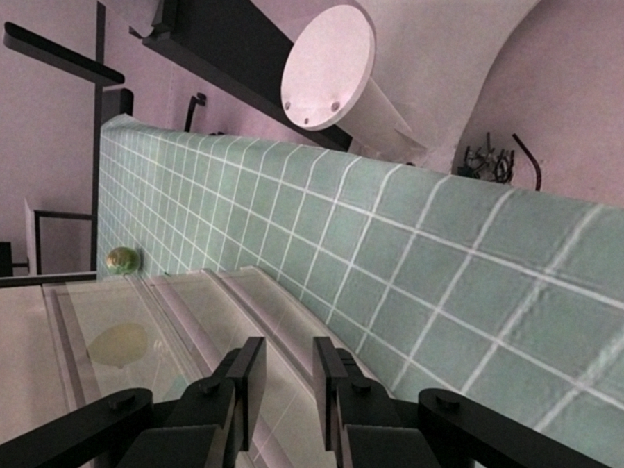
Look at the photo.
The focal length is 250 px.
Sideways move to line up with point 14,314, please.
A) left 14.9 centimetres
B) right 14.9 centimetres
A

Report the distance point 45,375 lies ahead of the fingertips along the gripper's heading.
1.2 centimetres

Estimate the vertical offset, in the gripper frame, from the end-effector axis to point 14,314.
up 1.2 centimetres

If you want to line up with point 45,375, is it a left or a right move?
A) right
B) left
B

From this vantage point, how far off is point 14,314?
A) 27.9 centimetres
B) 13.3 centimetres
B

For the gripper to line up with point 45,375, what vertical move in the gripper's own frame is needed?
down 1.0 centimetres

